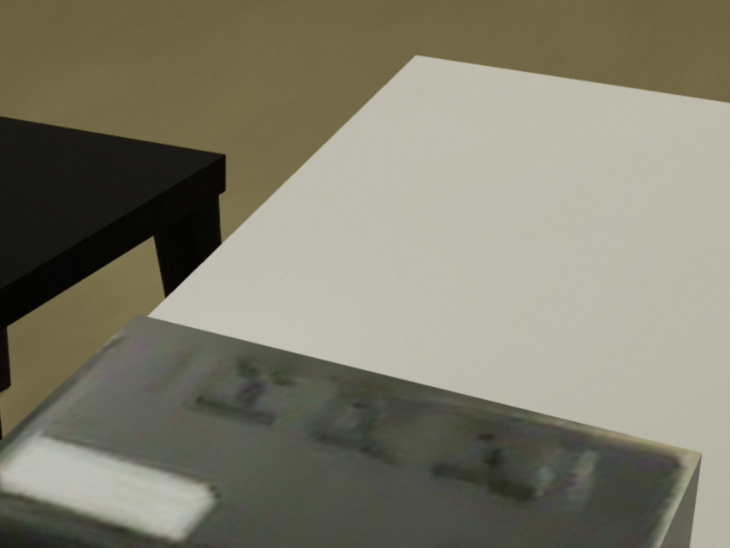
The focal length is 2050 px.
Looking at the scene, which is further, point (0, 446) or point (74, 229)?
point (74, 229)

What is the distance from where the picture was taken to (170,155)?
2.02 m

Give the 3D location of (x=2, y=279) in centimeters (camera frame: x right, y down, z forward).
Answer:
(-31.6, 0.5, 178.8)

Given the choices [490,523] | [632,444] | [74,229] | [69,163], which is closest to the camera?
[490,523]

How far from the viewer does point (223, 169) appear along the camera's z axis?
6.664ft

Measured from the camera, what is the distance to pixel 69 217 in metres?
1.90

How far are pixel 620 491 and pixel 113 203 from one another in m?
1.18

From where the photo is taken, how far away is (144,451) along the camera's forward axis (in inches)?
31.99

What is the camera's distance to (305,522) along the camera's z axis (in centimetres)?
77.4

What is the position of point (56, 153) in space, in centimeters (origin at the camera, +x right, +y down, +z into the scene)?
(-30.3, -11.8, 201.5)

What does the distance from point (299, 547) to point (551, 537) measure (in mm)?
95

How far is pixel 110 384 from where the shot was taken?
0.86 metres

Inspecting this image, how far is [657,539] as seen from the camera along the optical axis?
771mm

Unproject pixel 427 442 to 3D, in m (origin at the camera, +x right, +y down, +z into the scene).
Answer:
(0.025, 0.068, 0.825)

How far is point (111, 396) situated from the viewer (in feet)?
2.78

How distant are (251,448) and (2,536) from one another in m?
0.10

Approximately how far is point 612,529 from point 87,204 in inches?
47.61

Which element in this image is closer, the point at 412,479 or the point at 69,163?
the point at 412,479

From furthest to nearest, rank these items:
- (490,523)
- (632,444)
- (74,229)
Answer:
(74,229) → (632,444) → (490,523)

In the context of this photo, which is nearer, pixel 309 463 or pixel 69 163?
pixel 309 463

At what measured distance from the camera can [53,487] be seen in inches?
31.06

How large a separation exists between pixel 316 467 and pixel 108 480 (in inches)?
3.20

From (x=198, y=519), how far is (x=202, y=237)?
1.30 meters
